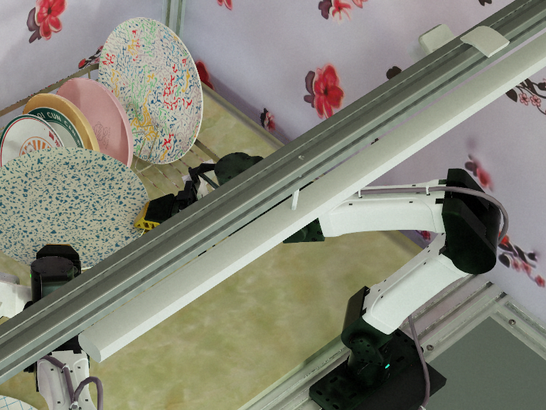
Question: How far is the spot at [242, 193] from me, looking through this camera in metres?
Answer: approximately 1.44 metres

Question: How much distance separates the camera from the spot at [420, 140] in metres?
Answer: approximately 1.61 metres

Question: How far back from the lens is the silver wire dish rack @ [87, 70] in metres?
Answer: approximately 2.86 metres

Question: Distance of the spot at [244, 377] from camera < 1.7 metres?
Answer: no

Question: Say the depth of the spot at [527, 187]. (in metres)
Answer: approximately 2.61 metres

